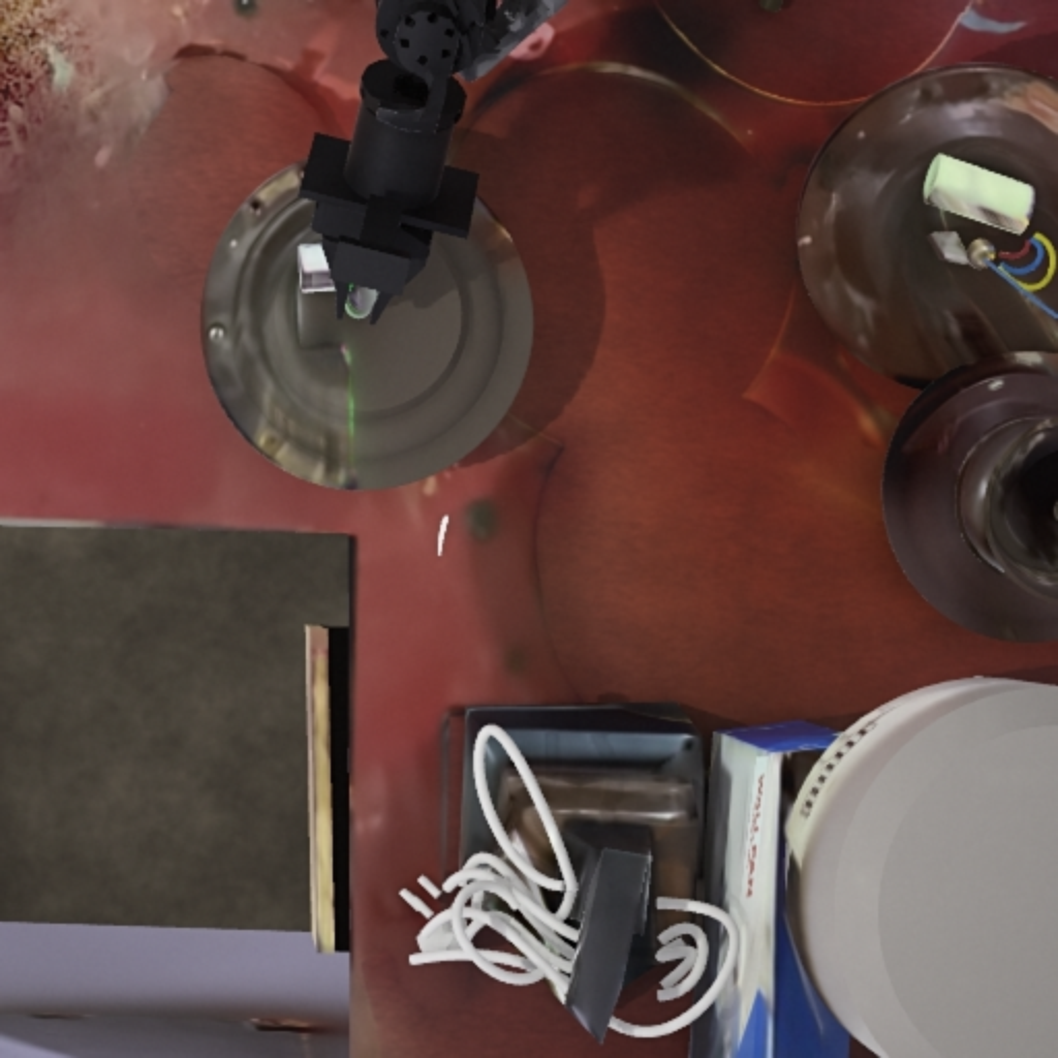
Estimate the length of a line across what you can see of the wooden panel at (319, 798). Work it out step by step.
True size: about 22.8 cm
Edge pixels: (316, 626), (323, 952)
Apparent size = sqrt((323 - 316)^2 + (952 - 626)^2) = 326 px
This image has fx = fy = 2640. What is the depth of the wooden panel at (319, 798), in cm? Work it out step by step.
Distance = focal length * true size / apparent size = 2640 * 22.8 / 326 = 184.6 cm
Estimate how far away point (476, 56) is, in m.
1.481
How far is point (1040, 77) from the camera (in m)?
1.701
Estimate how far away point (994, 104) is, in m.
1.699
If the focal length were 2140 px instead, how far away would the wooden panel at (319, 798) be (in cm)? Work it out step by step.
Distance = focal length * true size / apparent size = 2140 * 22.8 / 326 = 149.7 cm
